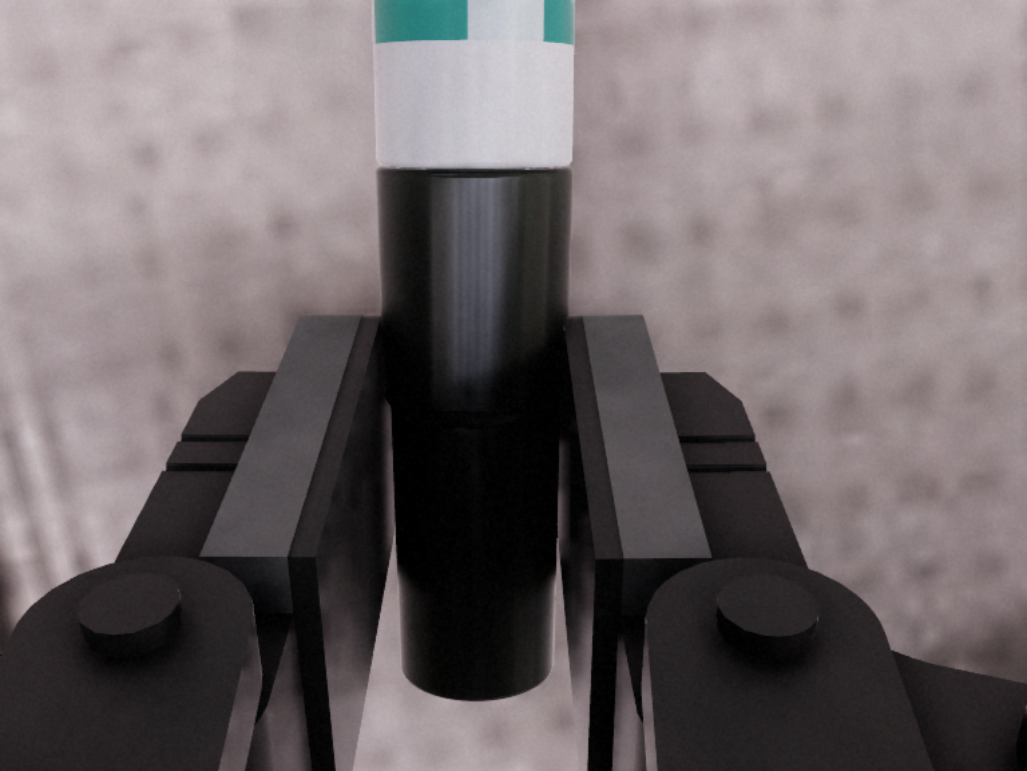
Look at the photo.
Could you tell me whether the black cylinder @ x=479, y=581 would fit into a gap 3.3 centimetres wide? (yes/no)
yes
What would a ruler say the black cylinder @ x=479, y=581 is, lengthwise? No need to be exact.
~4 centimetres
Compute the depth of the black cylinder @ x=479, y=581 in camera coordinates. No need to be exact.
~10 centimetres
